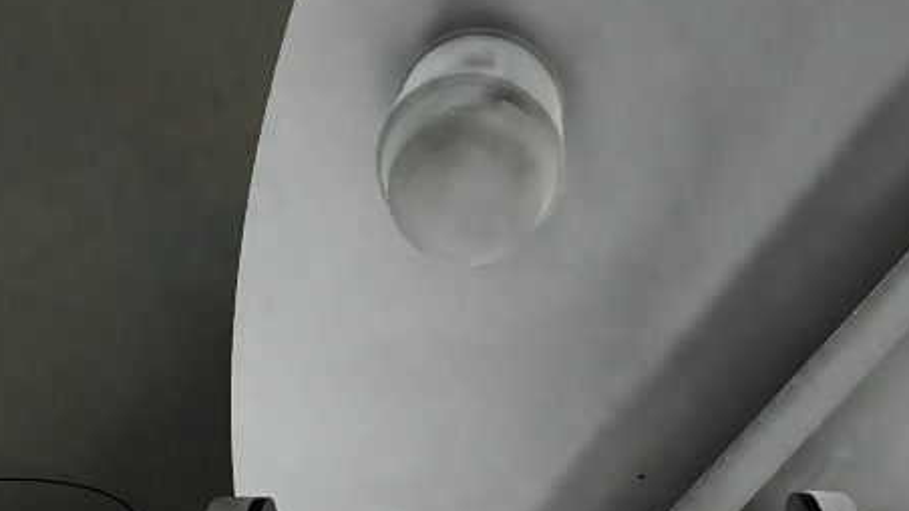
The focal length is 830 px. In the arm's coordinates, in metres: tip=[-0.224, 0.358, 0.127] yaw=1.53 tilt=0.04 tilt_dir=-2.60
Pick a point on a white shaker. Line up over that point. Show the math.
White shaker: pixel (481, 186)
Going straight down, the gripper lands at: (525, 209)
Error right in the picture ≈ -0.008 m
Error up in the picture ≈ 0.030 m
Picture right, in the arm's axes = (cos(yaw), sin(yaw)) = (cos(1.53), sin(1.53)) = (0.041, 0.999)
Picture up, in the arm's axes = (-sin(yaw), cos(yaw)) = (-0.999, 0.041)
Move = error right × picture right + error up × picture up = -0.008 × (0.041, 0.999) + 0.030 × (-0.999, 0.041) = (-0.030, -0.007) m
New position = tip + move = (-0.224, 0.358) + (-0.030, -0.007) = (-0.254, 0.351) m
Length of the move = √((-0.030)² + (-0.007)²) = 0.031 m
Already lined up (within 0.02 m)? 0.031 ≥ 0.02, so no
